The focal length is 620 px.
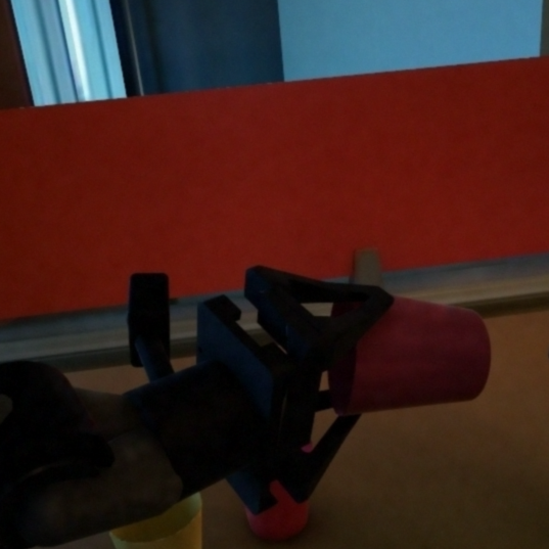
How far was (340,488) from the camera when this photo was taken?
61.9 centimetres

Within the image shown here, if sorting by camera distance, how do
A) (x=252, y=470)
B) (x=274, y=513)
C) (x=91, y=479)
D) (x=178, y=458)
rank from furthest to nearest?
1. (x=274, y=513)
2. (x=252, y=470)
3. (x=178, y=458)
4. (x=91, y=479)

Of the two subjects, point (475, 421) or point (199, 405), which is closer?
point (199, 405)

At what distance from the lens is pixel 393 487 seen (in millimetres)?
613

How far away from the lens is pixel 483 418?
71.0 cm

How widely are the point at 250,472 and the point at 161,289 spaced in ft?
0.382

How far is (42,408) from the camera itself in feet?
0.760

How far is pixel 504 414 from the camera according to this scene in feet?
2.341

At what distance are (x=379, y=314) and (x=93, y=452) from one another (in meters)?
0.159

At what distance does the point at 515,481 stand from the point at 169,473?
1.497 feet

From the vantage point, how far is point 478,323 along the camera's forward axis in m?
0.351

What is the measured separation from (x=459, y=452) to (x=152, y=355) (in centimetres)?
43.9

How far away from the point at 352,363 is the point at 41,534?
0.224m

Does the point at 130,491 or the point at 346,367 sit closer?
the point at 130,491

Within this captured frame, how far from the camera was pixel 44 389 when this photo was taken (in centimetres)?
24.2

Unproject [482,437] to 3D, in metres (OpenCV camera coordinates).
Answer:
(0.229, 0.180, 0.677)

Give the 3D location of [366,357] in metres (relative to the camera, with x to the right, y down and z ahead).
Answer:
(0.048, 0.044, 0.325)

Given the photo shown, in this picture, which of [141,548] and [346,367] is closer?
[346,367]

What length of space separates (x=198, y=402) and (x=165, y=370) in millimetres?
50

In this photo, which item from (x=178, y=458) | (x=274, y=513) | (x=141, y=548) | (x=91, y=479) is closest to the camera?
(x=91, y=479)

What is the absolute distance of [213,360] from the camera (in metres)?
0.310

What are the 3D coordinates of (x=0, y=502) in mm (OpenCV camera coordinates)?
(-94, 78, 214)

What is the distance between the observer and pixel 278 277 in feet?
1.032
